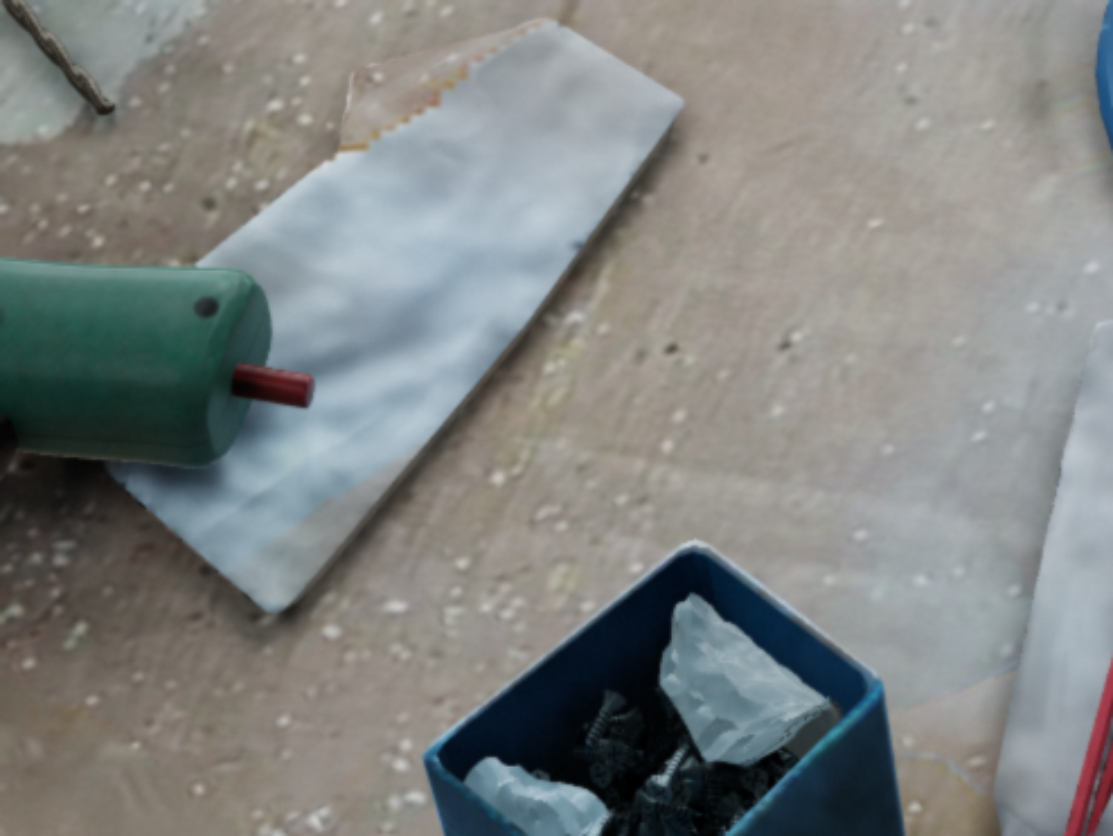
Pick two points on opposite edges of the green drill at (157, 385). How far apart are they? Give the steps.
Actual size ≈ 4.4 cm
Endpoints: (157, 265), (157, 463)
Apparent size = 463 − 265 = 198 px
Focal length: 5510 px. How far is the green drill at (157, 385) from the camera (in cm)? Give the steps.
Depth = focal length × actual size / apparent size = 5510 × 4.4 / 198 = 122.4 cm
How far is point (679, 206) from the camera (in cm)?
128.7
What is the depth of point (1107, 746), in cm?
118.1
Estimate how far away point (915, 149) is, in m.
1.289
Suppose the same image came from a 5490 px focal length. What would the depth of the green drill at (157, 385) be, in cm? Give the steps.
Depth = focal length × actual size / apparent size = 5490 × 4.4 / 198 = 122.0 cm
